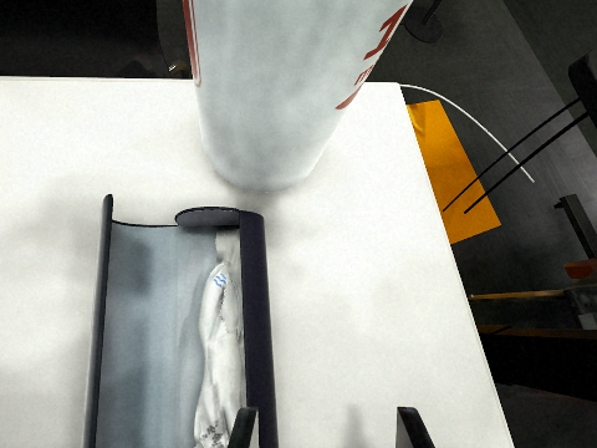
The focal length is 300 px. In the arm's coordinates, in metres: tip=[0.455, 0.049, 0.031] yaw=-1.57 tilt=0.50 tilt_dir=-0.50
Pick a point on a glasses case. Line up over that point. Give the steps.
Glasses case: pixel (153, 382)
Going straight down, the gripper lands at: (289, 379)
Error right in the picture ≈ -0.080 m
Error up in the picture ≈ 0.003 m
Picture right, in the arm's axes = (cos(yaw), sin(yaw)) = (cos(-1.57), sin(-1.57)) = (0.001, -1.000)
Picture up, in the arm's axes = (-sin(yaw), cos(yaw)) = (1.000, 0.001)
Move = error right × picture right + error up × picture up = -0.080 × (0.001, -1.000) + 0.003 × (1.000, 0.001) = (0.003, 0.080) m
Target = tip + move = (0.455, 0.049) + (0.003, 0.080) = (0.458, 0.129) m
Length of the move = √(0.003² + 0.080²) = 0.080 m
Lined up before moving (within 0.02 m)? 0.080 ≥ 0.02, so no
